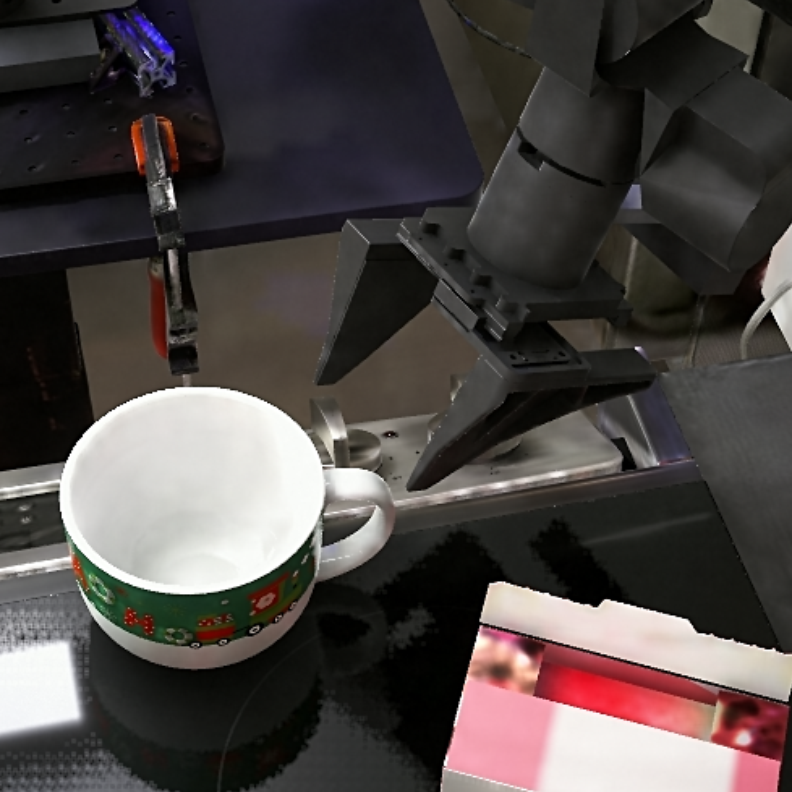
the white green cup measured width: 12.9 cm.
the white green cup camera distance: 95.1 cm.
